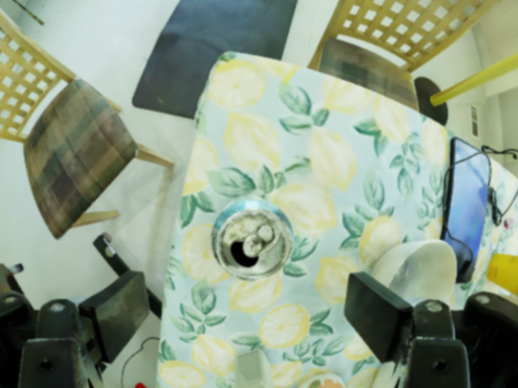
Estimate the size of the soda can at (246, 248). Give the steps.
Real size ≈ 6.2 cm
Edge pixels: (233, 276), (270, 202)
Size in pixels = √((270 - 233)² + (276 - 202)²) = 83 px
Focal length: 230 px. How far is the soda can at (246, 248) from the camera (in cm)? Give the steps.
Distance from the camera = focal length × real size / size in pixels = 230 × 6.2 / 83 = 17.2 cm
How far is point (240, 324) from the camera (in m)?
0.279
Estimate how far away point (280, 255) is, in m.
0.163
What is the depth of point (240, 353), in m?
0.279
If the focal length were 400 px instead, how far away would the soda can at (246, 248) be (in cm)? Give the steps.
Distance from the camera = focal length × real size / size in pixels = 400 × 6.2 / 83 = 29.9 cm
